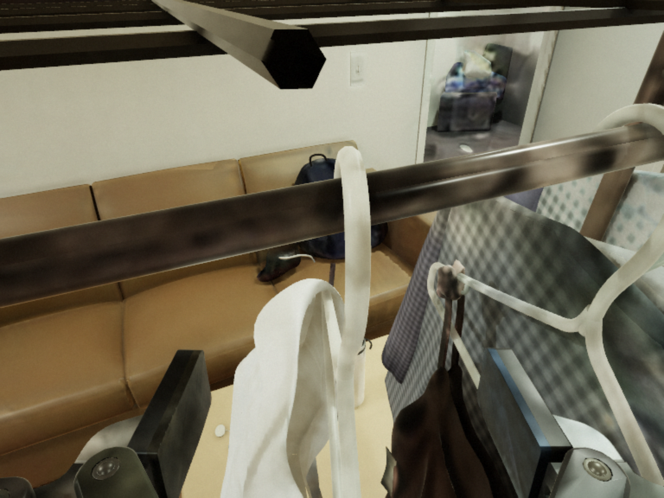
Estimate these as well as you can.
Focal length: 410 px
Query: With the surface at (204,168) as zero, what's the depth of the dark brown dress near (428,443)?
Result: -137.7 centimeters
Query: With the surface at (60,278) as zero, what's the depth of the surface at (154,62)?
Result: 152.1 centimeters
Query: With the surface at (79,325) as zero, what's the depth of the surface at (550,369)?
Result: -123.1 centimeters
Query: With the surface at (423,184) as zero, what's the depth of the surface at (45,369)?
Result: 122.2 centimeters
